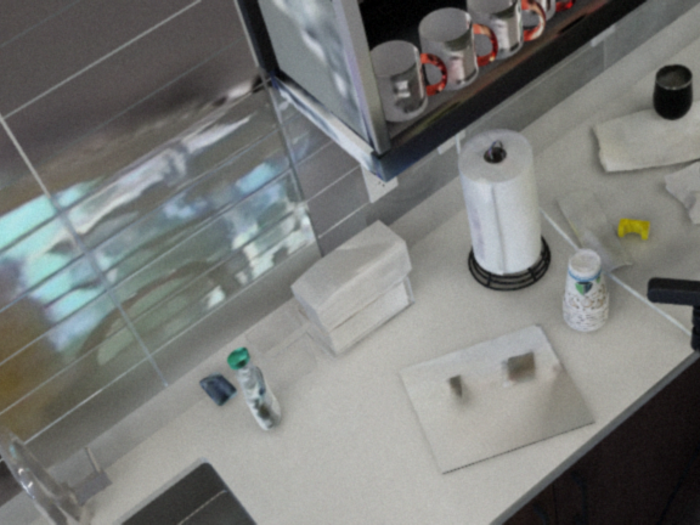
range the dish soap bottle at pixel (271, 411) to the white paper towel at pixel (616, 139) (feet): 3
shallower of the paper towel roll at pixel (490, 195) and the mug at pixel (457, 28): mug
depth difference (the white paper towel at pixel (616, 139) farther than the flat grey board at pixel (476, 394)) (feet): 1
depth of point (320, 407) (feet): 7
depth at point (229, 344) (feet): 7
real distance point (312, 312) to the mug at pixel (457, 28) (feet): 2
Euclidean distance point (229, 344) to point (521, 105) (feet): 3
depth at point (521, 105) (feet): 7
